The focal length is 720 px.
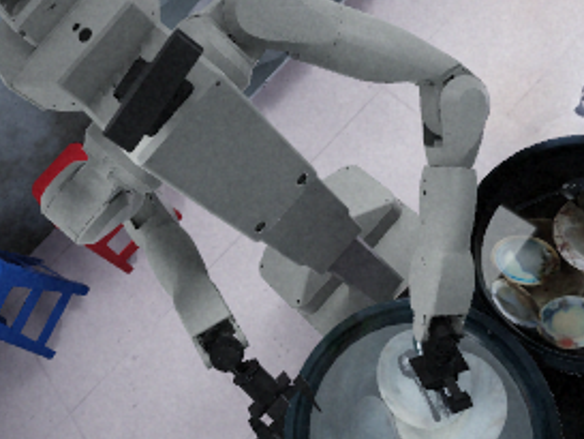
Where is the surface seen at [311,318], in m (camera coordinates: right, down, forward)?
(0.062, 0.321, 2.389)

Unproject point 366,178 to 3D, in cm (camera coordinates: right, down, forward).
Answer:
(24.1, -13.2, 234.1)

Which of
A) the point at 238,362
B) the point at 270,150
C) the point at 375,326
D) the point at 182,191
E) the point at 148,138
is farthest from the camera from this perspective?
the point at 375,326

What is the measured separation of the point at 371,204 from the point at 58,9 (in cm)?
137.3

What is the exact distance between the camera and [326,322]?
2365mm

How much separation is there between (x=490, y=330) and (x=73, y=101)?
0.967 m

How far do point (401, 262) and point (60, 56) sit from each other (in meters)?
1.498

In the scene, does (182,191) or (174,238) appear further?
(174,238)

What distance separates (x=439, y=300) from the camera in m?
1.344

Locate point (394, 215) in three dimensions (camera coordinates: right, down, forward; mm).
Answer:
(329, -14, 2340)

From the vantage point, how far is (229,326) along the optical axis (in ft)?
4.745

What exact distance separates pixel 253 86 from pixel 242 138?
5.478 feet

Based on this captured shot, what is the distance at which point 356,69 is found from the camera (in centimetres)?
124.9

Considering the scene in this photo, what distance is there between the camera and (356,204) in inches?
89.09

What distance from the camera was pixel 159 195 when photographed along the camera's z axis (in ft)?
5.291

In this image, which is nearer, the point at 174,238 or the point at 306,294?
the point at 174,238

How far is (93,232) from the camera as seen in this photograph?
46.13 inches

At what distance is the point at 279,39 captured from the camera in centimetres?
117.5

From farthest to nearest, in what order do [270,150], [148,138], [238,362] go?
[238,362], [270,150], [148,138]

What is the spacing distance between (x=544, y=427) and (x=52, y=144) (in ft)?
7.180

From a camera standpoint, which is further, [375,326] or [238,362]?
[375,326]

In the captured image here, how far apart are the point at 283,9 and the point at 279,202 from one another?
369mm

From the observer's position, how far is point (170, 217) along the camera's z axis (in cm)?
156.5
